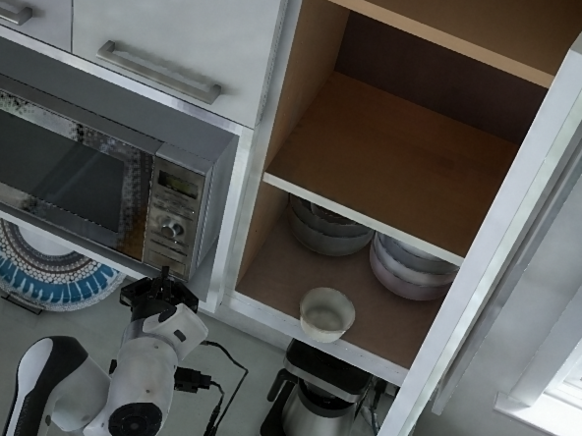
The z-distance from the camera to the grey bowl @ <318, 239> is 5.0ft.
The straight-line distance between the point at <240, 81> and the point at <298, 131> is 0.8ft.
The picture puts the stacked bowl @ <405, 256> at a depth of 4.8ft.
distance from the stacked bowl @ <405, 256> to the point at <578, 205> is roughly 1.1ft
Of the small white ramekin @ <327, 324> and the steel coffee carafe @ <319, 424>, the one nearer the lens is the small white ramekin.
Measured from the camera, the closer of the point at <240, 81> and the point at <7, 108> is the point at <240, 81>.
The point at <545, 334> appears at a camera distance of 5.8ft.
